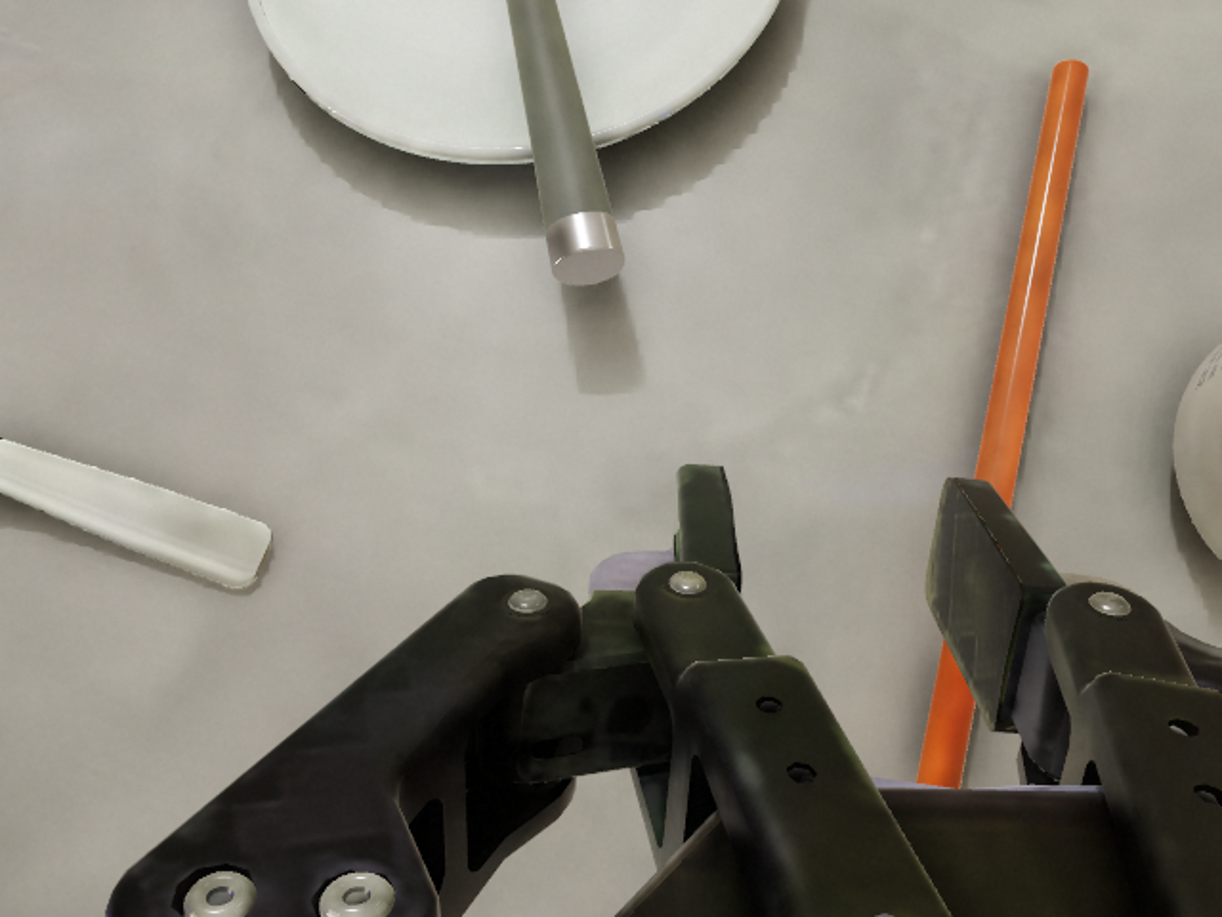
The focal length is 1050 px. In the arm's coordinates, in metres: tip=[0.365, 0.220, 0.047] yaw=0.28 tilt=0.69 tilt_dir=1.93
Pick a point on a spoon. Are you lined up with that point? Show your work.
Spoon: pixel (562, 117)
Spot straight below the gripper: (789, 584)
Gap right in the image ≈ -0.052 m
Gap up in the image ≈ 0.097 m
Image right, in the arm's axes = (cos(yaw), sin(yaw)) = (cos(0.28), sin(0.28)) = (0.961, 0.276)
Image up, in the arm's axes = (-sin(yaw), cos(yaw)) = (-0.276, 0.961)
Move = gap right * image right + gap up * image up = -0.052 * (0.961, 0.276) + 0.097 * (-0.276, 0.961) = (-0.077, 0.079) m
Goal = tip + move = (0.365, 0.220) + (-0.077, 0.079) = (0.288, 0.299) m
Length of the move = sqrt((-0.077)^2 + 0.079^2) = 0.110 m
Lined up (within 0.02 m)? 0.110 >= 0.02, so no
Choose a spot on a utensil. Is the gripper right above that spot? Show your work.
Utensil: pixel (228, 533)
Spot straight below the gripper: (789, 584)
Gap right in the image ≈ -0.123 m
Gap up in the image ≈ 0.006 m
Image right, in the arm's axes = (cos(yaw), sin(yaw)) = (cos(0.28), sin(0.28)) = (0.961, 0.276)
Image up, in the arm's axes = (-sin(yaw), cos(yaw)) = (-0.276, 0.961)
Move = gap right * image right + gap up * image up = -0.123 * (0.961, 0.276) + 0.006 * (-0.276, 0.961) = (-0.120, -0.028) m
Goal = tip + move = (0.365, 0.220) + (-0.120, -0.028) = (0.245, 0.192) m
Length of the move = sqrt((-0.120)^2 + (-0.028)^2) = 0.123 m
Lined up (within 0.02 m)? 0.123 >= 0.02, so no
